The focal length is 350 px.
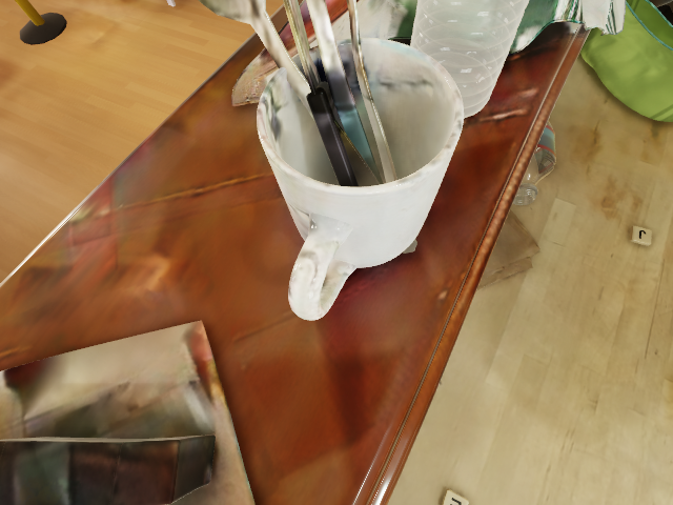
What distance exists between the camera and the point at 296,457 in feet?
0.589

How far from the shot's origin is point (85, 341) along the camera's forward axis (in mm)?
212

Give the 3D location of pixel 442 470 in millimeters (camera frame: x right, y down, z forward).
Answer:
(93, 192, 304)

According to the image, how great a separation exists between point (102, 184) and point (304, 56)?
202 millimetres

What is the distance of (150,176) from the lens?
0.859 feet

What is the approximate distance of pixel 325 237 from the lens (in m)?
0.142

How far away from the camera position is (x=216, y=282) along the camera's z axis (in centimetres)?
22.3

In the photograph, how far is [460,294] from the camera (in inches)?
8.52

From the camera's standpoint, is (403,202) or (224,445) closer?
(403,202)

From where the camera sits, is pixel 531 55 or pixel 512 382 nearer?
pixel 531 55

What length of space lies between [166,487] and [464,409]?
0.268 m

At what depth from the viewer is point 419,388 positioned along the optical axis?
19.4 centimetres

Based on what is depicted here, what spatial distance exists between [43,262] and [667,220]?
1.936ft

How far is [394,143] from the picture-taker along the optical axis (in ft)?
0.665

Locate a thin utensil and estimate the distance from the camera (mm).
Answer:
(355, 45), 152 mm

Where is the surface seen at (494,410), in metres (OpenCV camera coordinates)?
(0.146, 0.146, 0.320)

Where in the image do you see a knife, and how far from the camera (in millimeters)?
(340,164), 172 millimeters

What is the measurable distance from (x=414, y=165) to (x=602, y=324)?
0.952 feet

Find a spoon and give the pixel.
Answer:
(239, 13)

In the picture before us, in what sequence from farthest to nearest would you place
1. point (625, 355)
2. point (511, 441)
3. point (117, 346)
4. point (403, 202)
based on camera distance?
point (625, 355)
point (511, 441)
point (117, 346)
point (403, 202)
